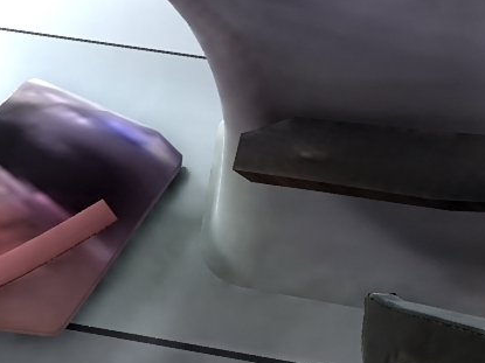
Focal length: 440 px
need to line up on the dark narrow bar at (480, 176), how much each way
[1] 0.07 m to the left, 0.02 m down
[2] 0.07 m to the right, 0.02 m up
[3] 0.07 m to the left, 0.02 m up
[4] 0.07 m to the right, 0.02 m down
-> 2
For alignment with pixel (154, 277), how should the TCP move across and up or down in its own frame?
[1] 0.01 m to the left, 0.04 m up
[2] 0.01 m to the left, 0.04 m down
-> 2
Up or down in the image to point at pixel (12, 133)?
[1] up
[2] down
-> 1
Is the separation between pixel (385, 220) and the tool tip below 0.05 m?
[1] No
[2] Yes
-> 1
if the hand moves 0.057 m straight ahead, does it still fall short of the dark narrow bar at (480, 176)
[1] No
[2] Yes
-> 1
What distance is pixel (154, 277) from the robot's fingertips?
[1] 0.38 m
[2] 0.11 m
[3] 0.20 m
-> 2
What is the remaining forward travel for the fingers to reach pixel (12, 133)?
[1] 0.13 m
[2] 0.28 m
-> 1
